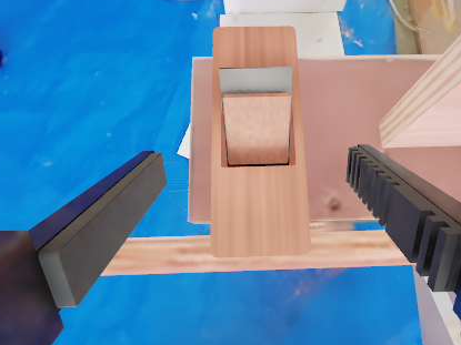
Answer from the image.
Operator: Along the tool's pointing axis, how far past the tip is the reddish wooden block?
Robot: 3.1cm
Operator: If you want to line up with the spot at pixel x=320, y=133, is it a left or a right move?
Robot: right
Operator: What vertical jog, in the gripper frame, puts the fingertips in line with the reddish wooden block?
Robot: 1.0cm up
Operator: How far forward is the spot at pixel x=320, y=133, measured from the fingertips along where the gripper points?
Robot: 6.1cm
